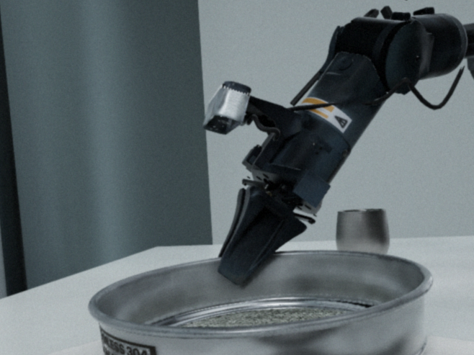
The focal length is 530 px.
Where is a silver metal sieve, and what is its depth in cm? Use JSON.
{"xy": [145, 305], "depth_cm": 38.4}
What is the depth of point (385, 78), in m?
0.425
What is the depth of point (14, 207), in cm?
140.7
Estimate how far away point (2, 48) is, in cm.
138.2
